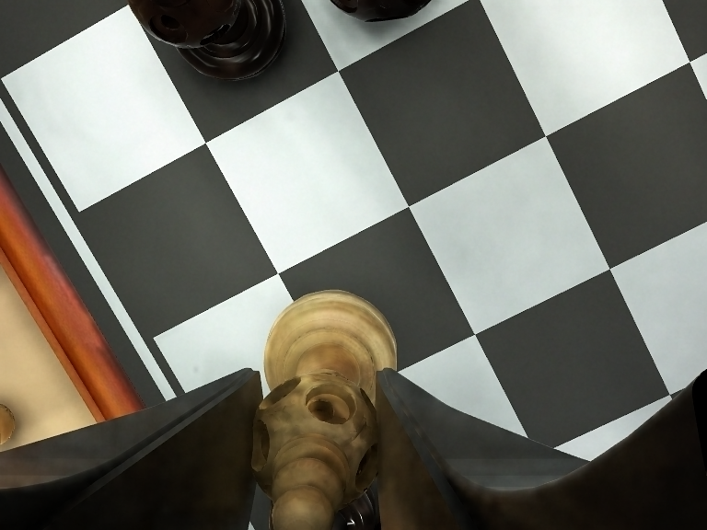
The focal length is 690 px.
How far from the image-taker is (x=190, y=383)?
193mm

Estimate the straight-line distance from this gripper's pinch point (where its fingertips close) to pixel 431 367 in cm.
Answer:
7.8

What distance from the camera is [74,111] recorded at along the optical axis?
0.596 ft

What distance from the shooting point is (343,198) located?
183 mm

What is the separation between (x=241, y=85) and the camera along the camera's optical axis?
0.587ft

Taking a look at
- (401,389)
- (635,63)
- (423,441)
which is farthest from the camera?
(635,63)

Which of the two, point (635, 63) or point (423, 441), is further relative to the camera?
point (635, 63)

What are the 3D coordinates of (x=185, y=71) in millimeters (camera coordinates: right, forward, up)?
(-44, 179, 50)

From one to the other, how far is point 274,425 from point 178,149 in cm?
10.4

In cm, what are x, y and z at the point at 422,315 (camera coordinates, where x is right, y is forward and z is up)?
(1.9, 18.7, -1.4)

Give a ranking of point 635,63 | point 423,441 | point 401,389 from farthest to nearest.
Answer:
point 635,63 > point 401,389 > point 423,441

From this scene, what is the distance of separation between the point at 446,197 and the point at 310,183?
3.6cm

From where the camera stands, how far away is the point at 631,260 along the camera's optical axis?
18.3 cm

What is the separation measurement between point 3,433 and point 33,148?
8.9 cm

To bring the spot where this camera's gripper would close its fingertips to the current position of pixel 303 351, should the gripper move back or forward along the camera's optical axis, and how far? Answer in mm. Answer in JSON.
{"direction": "forward", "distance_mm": 20}

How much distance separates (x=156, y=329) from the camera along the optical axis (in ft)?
0.63

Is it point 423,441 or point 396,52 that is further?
point 396,52

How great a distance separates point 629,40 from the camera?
17.3 centimetres

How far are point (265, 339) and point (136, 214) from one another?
0.159 ft

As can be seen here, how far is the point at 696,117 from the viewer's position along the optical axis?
0.577 feet

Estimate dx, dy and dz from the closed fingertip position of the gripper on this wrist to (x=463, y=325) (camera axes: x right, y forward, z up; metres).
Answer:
(0.037, 0.070, 0.005)

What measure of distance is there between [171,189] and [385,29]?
0.07m

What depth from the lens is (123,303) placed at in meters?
0.19

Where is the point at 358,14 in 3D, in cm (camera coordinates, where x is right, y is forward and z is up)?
(0.1, 15.6, 5.7)

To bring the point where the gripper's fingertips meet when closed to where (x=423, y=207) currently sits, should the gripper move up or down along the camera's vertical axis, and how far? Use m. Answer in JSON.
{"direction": "up", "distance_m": 0.036}

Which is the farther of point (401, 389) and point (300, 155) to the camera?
point (300, 155)

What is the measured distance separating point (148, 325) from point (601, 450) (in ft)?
0.43
